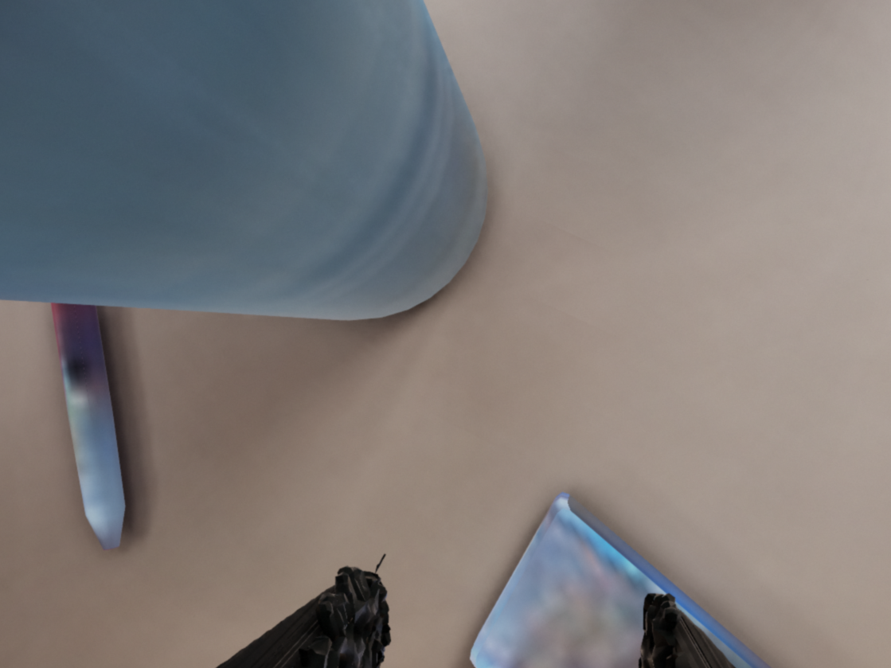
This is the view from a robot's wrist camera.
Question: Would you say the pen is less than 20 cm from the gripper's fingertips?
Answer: Yes

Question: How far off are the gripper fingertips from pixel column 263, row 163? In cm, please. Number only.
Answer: 6.5

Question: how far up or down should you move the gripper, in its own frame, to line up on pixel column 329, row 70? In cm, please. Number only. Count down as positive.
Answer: -6.7

